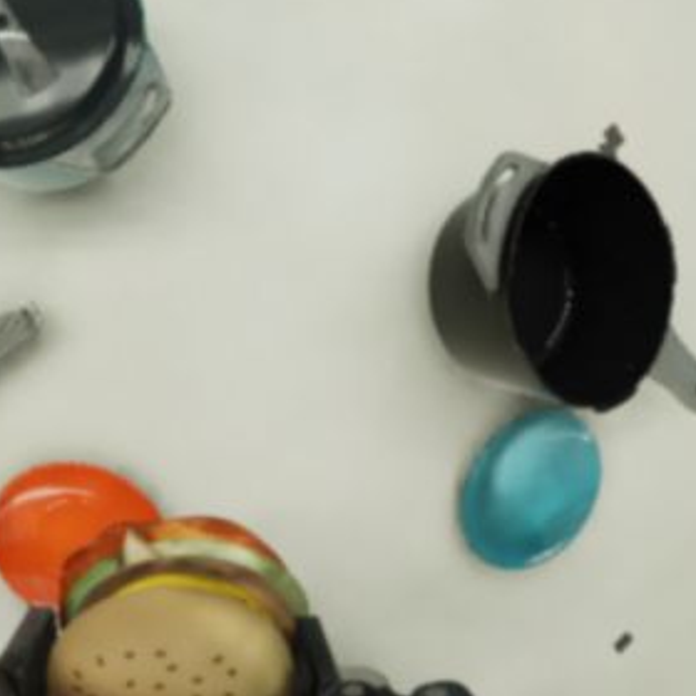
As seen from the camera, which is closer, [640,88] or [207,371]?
[207,371]

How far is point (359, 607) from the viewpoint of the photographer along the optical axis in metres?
0.332

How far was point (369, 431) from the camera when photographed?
1.058ft

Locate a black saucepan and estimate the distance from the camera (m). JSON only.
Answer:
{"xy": [538, 249], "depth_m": 0.331}

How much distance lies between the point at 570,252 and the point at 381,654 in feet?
0.866

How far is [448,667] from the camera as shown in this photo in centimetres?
35.2

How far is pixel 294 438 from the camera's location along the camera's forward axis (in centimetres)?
31.3

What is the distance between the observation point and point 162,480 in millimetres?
298

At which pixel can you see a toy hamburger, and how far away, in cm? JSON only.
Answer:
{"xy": [137, 637], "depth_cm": 12.7}

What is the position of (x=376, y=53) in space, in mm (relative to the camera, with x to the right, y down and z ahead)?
(22, -165, 307)

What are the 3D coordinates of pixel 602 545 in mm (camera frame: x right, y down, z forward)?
(178, 140, 372)

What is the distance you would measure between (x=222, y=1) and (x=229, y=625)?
30.4cm

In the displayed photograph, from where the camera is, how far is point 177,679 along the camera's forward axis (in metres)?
0.126

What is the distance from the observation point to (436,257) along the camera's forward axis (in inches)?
11.46

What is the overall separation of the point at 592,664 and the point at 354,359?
311 millimetres

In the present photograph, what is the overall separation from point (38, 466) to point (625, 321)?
31.6cm

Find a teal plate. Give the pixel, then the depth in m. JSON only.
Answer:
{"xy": [505, 493], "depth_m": 0.344}

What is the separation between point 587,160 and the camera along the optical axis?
253 millimetres

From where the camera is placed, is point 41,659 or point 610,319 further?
point 610,319
